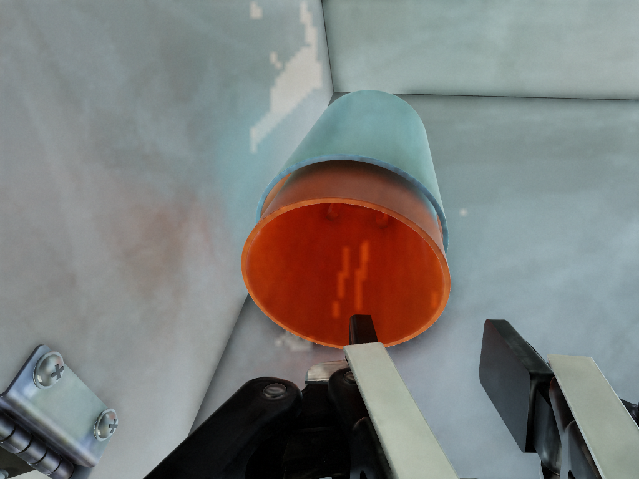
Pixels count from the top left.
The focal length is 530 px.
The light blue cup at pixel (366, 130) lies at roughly 20.5cm from the camera.
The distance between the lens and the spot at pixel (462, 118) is 31.6cm.
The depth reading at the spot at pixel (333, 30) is 32.2cm.
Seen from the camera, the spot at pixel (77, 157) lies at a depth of 13.2cm.
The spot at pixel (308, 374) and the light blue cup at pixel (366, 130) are 10.7cm apart.
